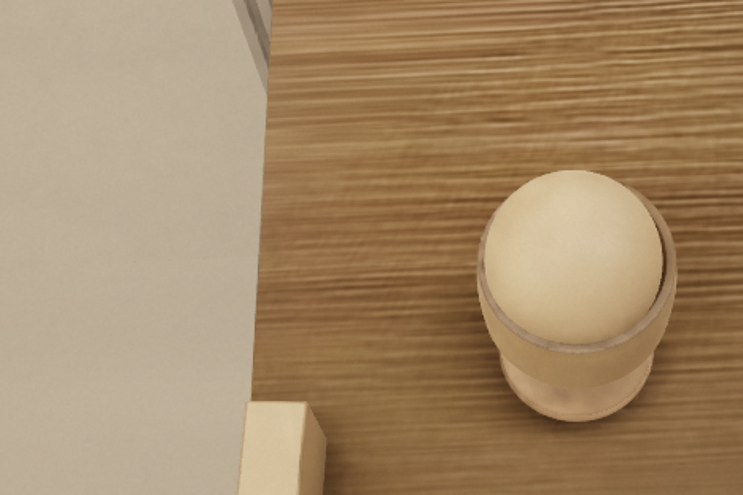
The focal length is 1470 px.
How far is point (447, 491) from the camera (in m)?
0.379
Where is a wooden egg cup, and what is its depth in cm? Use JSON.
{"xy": [624, 366], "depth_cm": 34.9}
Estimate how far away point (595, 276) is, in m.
0.325
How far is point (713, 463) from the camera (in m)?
0.380
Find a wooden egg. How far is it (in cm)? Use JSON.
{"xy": [589, 260], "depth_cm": 32.5}
